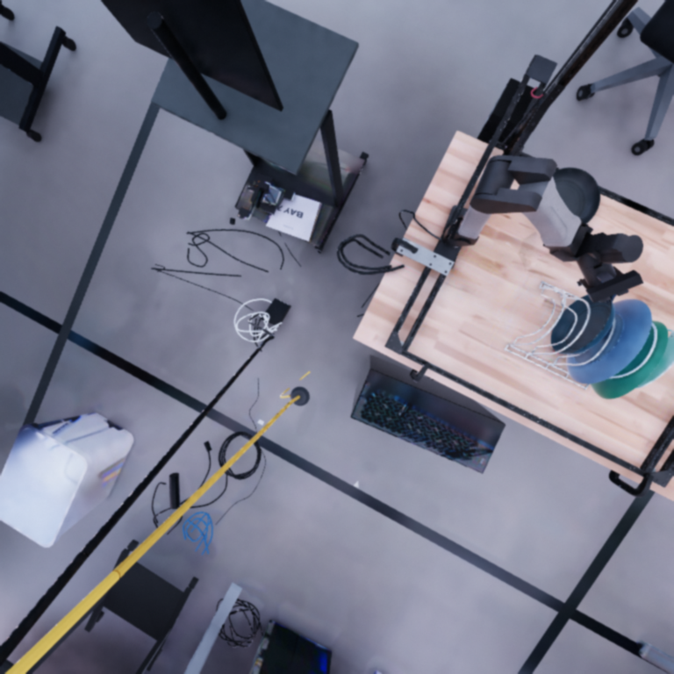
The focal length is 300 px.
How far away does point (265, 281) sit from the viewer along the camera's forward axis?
6.183 ft

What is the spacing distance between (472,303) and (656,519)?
1.95 m

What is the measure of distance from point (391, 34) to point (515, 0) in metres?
0.68

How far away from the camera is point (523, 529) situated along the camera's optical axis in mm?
1803

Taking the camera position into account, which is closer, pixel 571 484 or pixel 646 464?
pixel 646 464

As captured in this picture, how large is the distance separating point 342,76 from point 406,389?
1.17 meters

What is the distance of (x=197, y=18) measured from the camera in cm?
70.0

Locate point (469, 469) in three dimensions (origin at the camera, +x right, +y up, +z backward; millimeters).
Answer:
(812, -812, -1816)

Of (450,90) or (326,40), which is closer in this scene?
(326,40)

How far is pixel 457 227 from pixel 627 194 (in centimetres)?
150.3

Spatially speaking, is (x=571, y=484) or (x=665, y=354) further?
(x=571, y=484)

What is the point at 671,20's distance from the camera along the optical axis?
45.68 inches

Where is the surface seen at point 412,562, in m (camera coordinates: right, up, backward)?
(0.477, -1.436, -1.889)

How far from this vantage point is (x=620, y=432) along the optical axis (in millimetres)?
972

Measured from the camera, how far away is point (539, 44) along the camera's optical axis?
164.2cm

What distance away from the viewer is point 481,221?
0.74 m

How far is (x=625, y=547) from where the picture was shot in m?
1.75
